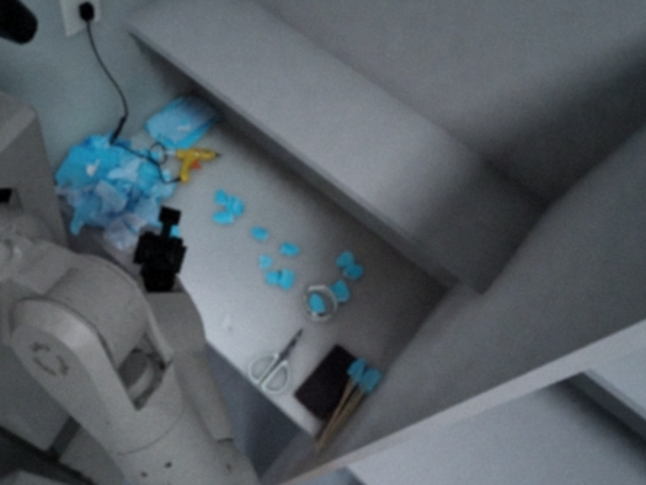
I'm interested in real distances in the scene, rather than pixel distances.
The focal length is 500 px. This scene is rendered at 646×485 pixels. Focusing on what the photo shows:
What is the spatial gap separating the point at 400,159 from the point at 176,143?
628 mm

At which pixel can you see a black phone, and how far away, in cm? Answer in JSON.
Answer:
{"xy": [326, 383], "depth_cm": 111.8}

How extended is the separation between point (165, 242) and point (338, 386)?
1.620 ft

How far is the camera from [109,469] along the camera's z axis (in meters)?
1.270

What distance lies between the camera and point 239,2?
1173 millimetres

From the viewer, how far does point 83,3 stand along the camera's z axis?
35.45 inches

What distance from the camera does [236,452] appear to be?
0.738 m

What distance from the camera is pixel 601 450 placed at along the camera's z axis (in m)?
1.270

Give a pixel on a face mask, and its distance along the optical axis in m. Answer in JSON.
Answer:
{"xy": [181, 112], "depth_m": 1.397}

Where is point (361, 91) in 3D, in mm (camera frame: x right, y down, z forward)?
(53, -306, 1127)

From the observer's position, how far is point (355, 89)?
112.4 cm

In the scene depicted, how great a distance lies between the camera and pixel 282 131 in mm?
997

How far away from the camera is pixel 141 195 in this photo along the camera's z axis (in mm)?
1199

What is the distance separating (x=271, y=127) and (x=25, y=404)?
0.677 m

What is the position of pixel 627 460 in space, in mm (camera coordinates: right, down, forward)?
(642, 497, 1278)

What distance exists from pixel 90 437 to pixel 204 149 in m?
0.885
